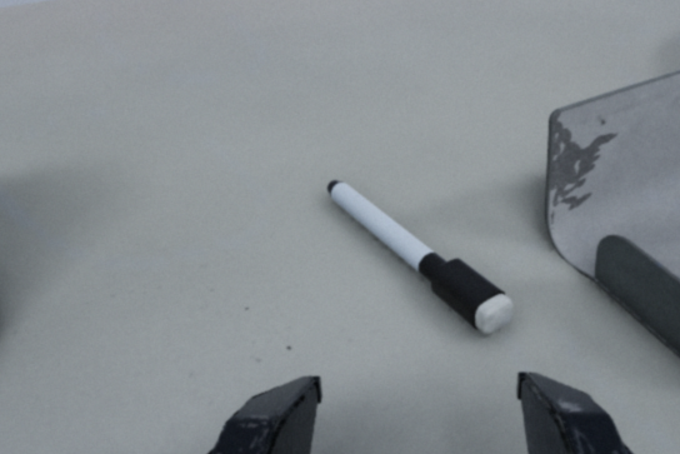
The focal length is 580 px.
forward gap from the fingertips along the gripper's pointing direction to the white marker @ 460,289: 7 cm
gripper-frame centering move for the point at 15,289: left by 16 cm, down by 3 cm
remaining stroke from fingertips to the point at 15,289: 10 cm
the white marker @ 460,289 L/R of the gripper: right
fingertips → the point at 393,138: 21 cm
